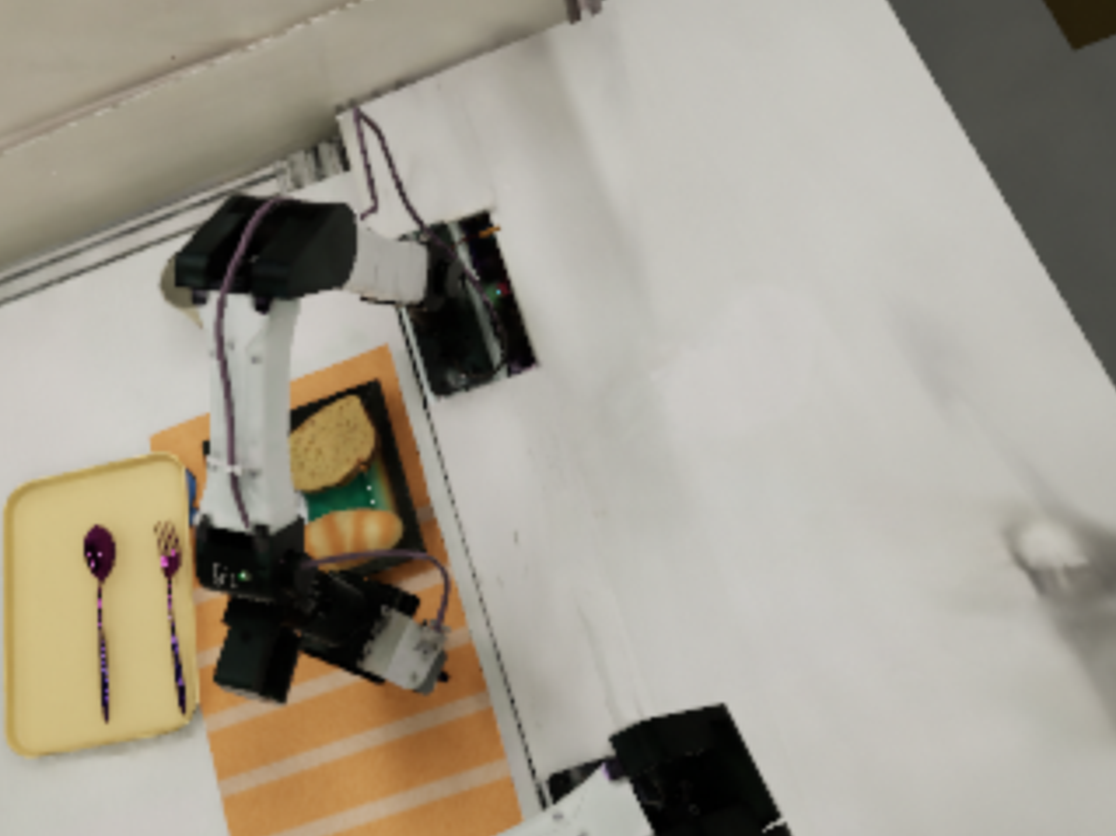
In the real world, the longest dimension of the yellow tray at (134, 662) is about 1 ft.
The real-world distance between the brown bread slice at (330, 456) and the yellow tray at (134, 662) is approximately 1 ft.
